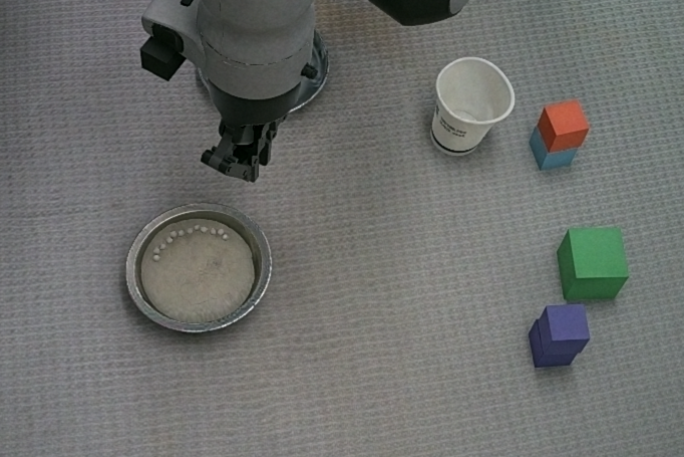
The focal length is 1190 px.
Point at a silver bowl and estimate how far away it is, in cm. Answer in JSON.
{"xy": [208, 210], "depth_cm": 114.2}
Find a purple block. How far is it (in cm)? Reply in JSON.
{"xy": [554, 322], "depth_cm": 106.9}
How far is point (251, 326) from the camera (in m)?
1.129
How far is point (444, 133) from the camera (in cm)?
119.5
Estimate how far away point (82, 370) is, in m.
1.100
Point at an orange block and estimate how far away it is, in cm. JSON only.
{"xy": [570, 127], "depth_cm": 116.9}
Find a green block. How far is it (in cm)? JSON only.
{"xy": [585, 278], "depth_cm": 111.6}
